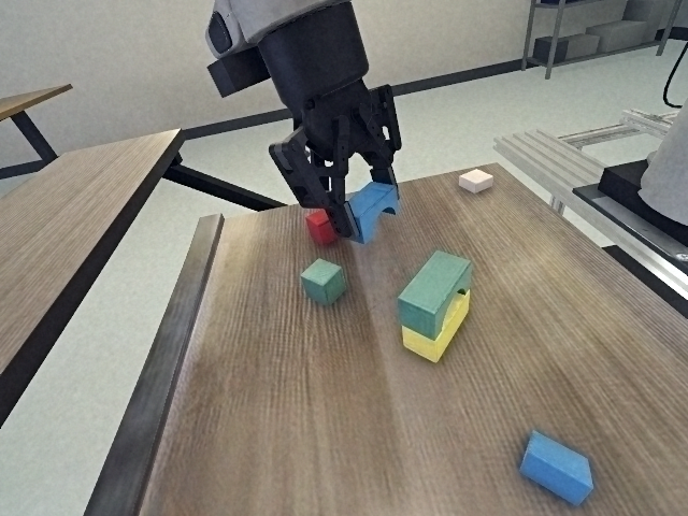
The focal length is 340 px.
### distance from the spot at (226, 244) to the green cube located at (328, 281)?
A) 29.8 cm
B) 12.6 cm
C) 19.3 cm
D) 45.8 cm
C

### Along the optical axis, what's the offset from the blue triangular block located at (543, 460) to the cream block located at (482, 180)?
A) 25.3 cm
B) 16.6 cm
A

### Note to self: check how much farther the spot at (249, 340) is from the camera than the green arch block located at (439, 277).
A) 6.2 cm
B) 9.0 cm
A

